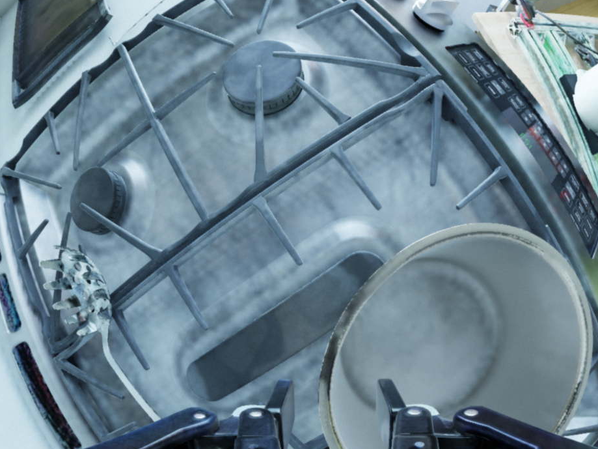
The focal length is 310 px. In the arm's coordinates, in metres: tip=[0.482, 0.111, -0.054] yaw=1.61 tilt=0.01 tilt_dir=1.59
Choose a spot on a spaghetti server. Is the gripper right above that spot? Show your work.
Spaghetti server: at (66, 282)
Spot straight below the gripper: (333, 388)
Error right in the image: about -0.256 m
Error up in the image: about 0.039 m
Image right, in the arm's axes = (cos(yaw), sin(yaw)) = (cos(1.61), sin(1.61)) = (-0.039, 0.999)
Image up, in the arm's axes = (-sin(yaw), cos(yaw)) = (-0.999, -0.039)
Move = error right * image right + error up * image up = -0.256 * (-0.039, 0.999) + 0.039 * (-0.999, -0.039) = (-0.029, -0.257) m
Goal = tip + move = (0.482, 0.111) + (-0.029, -0.257) = (0.453, -0.146) m
Distance to move = sqrt((-0.029)^2 + (-0.257)^2) = 0.259 m
Lined up (within 0.02 m)? 0.259 >= 0.02, so no
